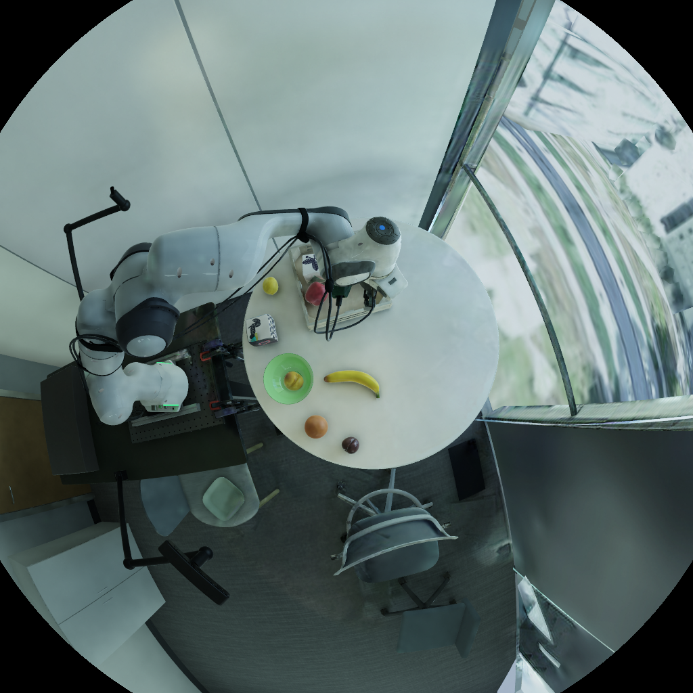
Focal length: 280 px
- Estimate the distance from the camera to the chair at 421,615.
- Maybe 1184 mm.
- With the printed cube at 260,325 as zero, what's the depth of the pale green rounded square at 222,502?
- Looks like 510 mm.
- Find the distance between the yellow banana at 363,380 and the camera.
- Roughly 854 mm from the viewpoint.
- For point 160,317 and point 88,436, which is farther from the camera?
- Point 88,436 is deeper.
